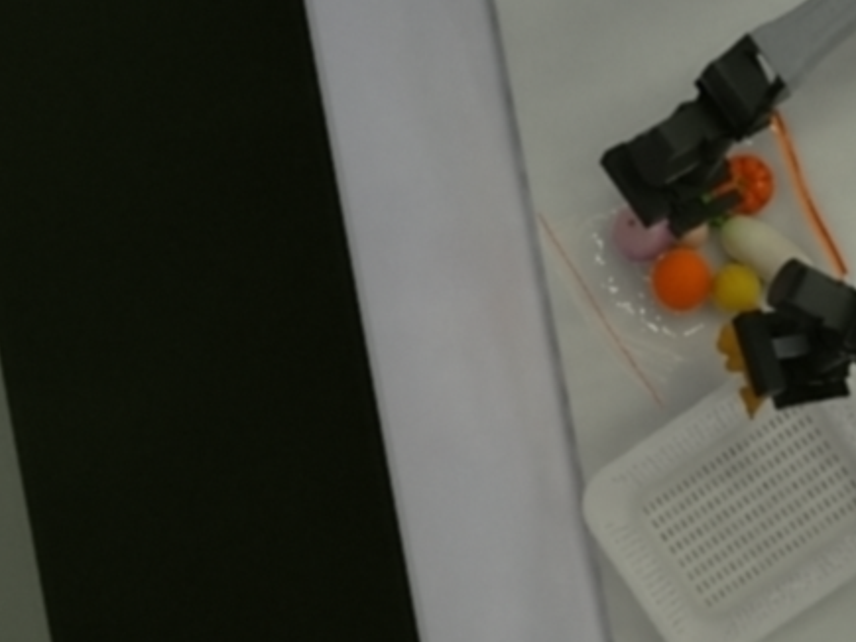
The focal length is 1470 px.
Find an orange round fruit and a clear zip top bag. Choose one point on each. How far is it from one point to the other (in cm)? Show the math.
Orange round fruit: pixel (681, 290), depth ≈ 179.9 cm
Clear zip top bag: pixel (583, 253), depth ≈ 184.4 cm
Gap in the image plane ≈ 13.3 cm
Depth gap = 184.4 - 179.9 = 4.5 cm
Straight-line distance = √(gap in the image plane² + depth gap²) = √(13.3² + 4.5²) = 14.0 cm
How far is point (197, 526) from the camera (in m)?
2.71
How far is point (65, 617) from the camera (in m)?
2.73
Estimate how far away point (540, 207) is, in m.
1.89
